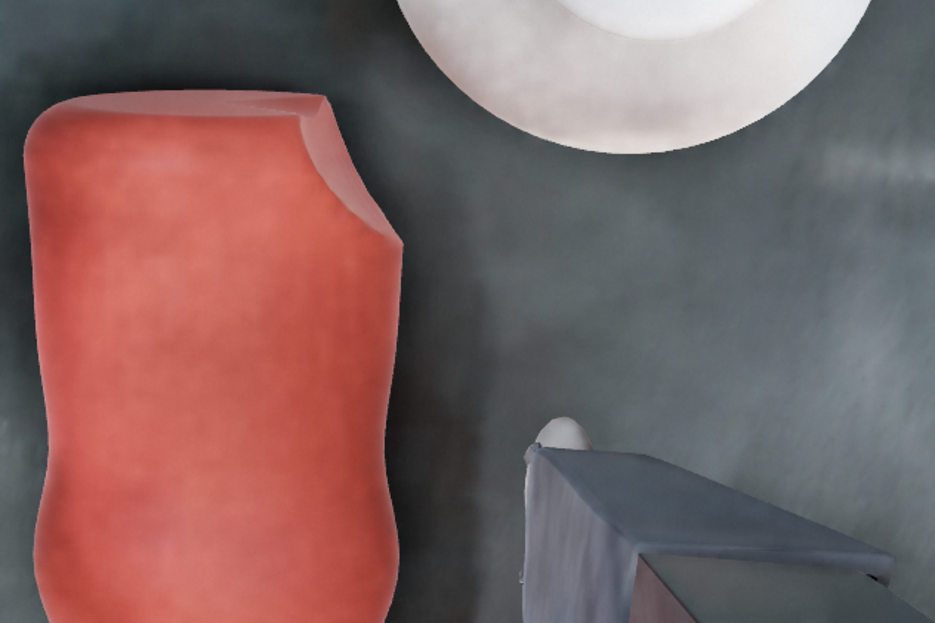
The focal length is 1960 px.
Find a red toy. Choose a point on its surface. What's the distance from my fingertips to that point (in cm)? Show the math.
Where the fingertips would meet: at (180, 522), depth ~ 14.0 cm
Red toy: at (157, 526), depth ~ 15.4 cm
Ahead = object depth - fingertip depth = 15.4 - 14.0 = 1.4 cm
Right of the fingertips ~ -0.3 cm
Down from the fingertips ~ 0.3 cm
Distance = sqrt(ahead**2 + right**2 + down**2) = sqrt(1.4**2 + (-0.3)**2 + 0.3**2) = 1.5 cm
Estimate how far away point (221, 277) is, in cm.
14.9
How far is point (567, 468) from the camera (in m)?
0.124
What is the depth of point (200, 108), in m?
0.156
